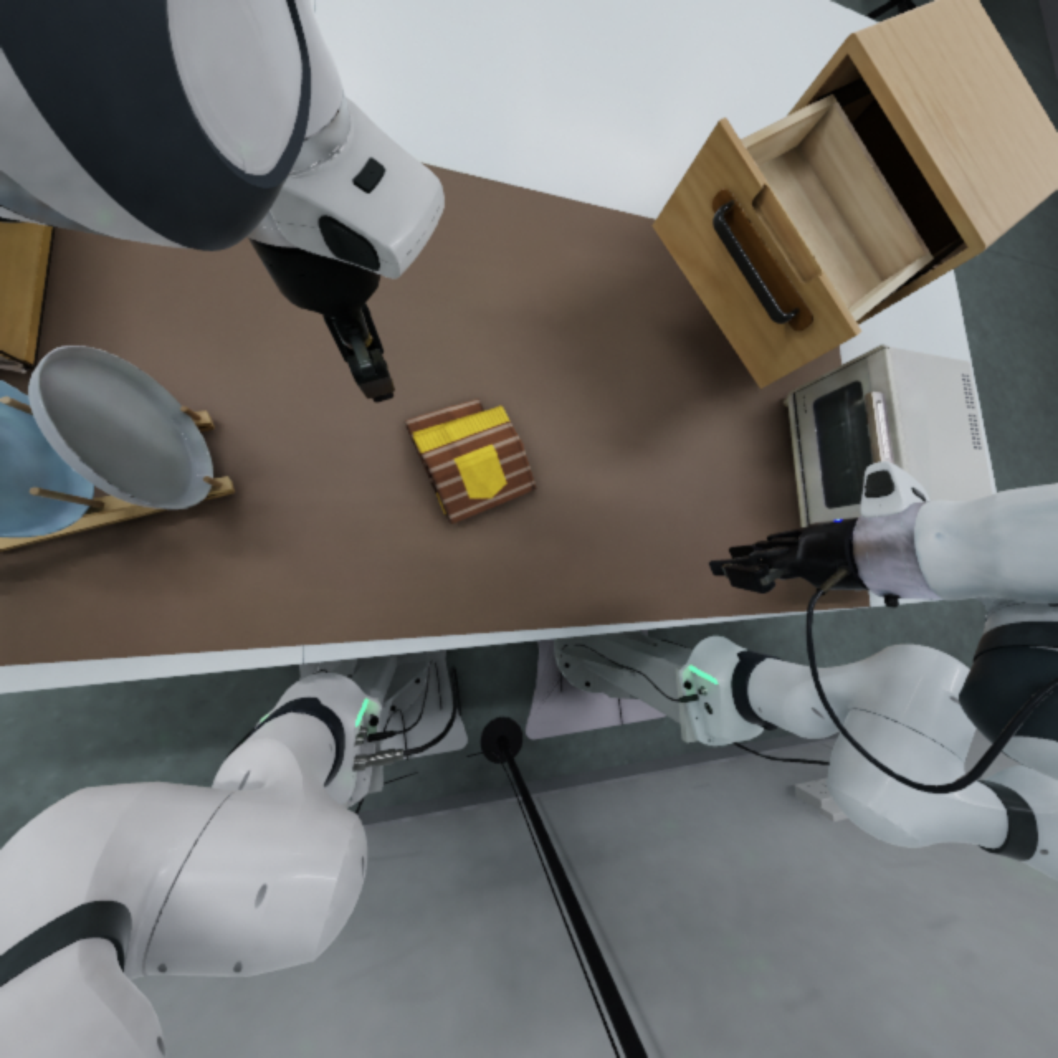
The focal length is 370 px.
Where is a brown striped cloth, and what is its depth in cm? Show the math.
Pixel: (455, 458)
Endpoints: (451, 406), (494, 505)
Size in the image = sqrt((494 - 451)^2 + (505 - 406)^2) = 108 px
True size: about 17.8 cm
Depth = focal length * true size / size in the image = 370 * 17.8 / 108 = 61.0 cm
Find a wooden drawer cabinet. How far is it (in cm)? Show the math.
Pixel: (815, 238)
Endpoints: (803, 94), (928, 284)
Size in the image = sqrt((928 - 803)^2 + (284 - 94)^2) = 227 px
True size: about 33.9 cm
Depth = focal length * true size / size in the image = 370 * 33.9 / 227 = 55.3 cm
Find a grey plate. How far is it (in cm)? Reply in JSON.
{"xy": [136, 422], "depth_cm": 44.1}
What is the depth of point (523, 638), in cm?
61.4
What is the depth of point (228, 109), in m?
0.11
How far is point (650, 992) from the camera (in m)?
0.66
